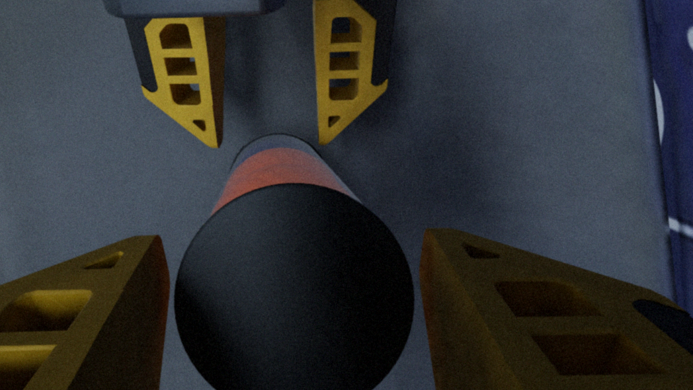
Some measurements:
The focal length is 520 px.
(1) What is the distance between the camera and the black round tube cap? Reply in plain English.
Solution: Approximately 0.090m.
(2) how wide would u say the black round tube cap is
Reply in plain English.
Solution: 0.042m or so.
